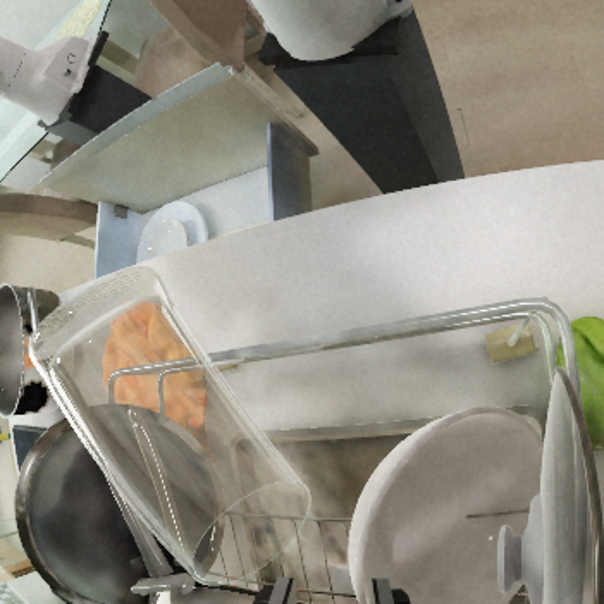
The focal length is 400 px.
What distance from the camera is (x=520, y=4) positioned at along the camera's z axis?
3.568 ft

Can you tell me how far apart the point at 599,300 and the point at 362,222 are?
21.8cm

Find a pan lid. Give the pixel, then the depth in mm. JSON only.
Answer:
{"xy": [563, 527], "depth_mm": 100}

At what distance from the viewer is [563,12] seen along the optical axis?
1.006 m

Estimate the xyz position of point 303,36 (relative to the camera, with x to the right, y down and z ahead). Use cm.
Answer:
(-0.6, -27.9, 36.1)

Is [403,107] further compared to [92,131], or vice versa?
[92,131]

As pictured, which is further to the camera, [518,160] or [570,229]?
[518,160]

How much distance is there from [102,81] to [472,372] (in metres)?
0.896

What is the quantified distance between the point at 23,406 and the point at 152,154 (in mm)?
568

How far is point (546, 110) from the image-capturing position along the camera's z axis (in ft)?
3.409

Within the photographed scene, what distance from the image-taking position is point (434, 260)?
1.061 ft

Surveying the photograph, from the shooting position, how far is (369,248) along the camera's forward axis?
352 mm

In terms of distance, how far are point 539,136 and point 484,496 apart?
4.009 ft

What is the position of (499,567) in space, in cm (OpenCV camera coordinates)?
(8.8, 12.2, 13.9)

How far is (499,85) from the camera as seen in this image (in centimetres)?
111.8

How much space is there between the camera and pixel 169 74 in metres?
1.166

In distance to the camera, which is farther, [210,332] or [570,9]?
[570,9]

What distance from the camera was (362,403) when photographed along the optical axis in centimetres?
34.1
